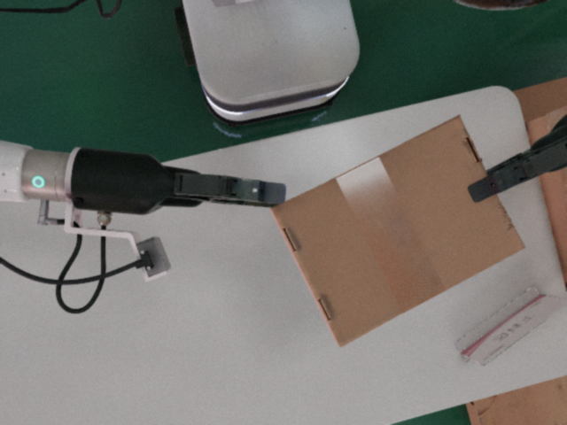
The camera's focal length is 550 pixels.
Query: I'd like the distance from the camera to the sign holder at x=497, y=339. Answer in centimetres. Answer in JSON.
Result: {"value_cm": 103.4}
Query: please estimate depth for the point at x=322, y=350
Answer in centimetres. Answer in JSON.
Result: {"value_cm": 106.9}
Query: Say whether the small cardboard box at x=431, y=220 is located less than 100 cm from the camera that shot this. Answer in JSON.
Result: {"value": true}
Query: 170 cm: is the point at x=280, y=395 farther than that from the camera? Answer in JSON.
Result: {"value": false}
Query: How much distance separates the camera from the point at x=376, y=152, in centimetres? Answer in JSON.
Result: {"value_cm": 108.8}
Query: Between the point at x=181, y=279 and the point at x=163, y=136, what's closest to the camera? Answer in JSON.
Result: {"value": "point at x=181, y=279"}
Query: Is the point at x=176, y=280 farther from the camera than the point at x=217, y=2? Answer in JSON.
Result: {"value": false}
